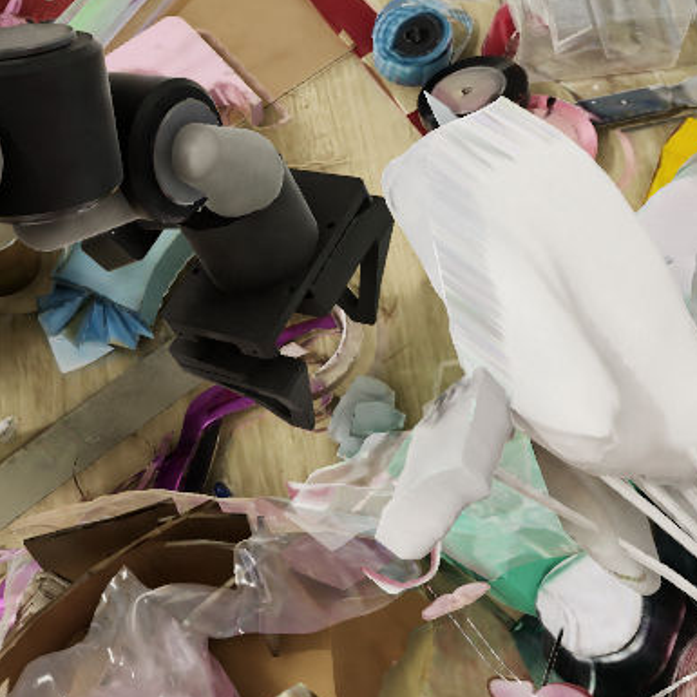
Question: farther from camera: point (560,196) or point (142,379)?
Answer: Point (142,379)

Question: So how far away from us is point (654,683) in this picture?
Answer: 613 mm

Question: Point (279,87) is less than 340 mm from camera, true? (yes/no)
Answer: No

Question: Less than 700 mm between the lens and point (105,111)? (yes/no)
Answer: Yes

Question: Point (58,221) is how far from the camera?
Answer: 460 mm

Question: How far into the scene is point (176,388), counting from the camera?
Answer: 733 mm

